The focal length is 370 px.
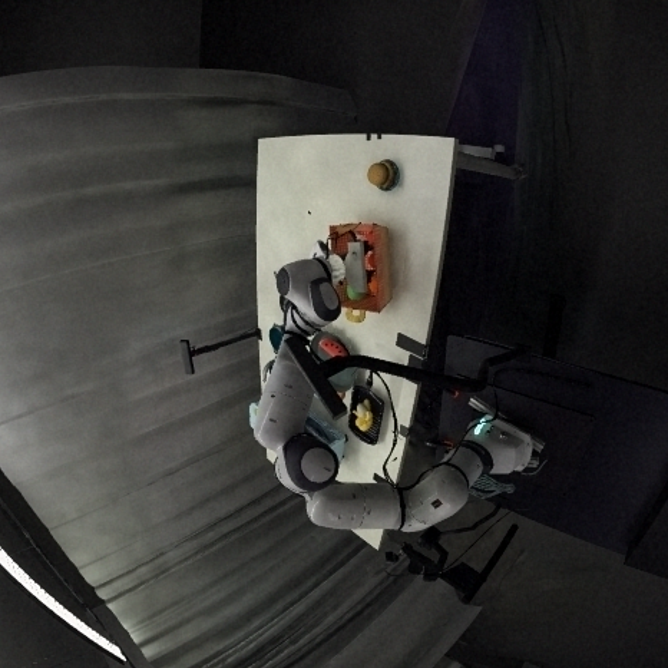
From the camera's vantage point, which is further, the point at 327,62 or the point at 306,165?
the point at 327,62

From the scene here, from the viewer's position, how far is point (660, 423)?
25.55 inches

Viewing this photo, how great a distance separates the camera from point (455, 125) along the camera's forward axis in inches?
59.91

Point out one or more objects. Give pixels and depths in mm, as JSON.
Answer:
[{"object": "toy hamburger", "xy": [376, 171], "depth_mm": 957}]

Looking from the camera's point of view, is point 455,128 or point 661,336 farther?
point 455,128

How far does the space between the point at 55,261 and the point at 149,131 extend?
0.61 metres

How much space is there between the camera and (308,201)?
1.29m

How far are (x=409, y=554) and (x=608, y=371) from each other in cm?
118.8

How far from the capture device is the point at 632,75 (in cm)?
84.4

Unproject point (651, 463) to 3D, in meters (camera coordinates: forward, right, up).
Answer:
(0.677, 0.852, -0.359)

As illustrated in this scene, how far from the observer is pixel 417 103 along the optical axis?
1615 millimetres

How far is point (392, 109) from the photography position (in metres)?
1.73

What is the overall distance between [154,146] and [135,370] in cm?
97.4

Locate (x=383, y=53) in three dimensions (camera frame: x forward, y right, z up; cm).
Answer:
(162.8, 26.6, 158.4)

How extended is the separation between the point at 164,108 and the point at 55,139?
0.46m

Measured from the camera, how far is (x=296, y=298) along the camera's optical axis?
34.30 inches

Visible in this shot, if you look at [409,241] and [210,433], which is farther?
[210,433]

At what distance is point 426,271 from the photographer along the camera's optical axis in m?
1.02
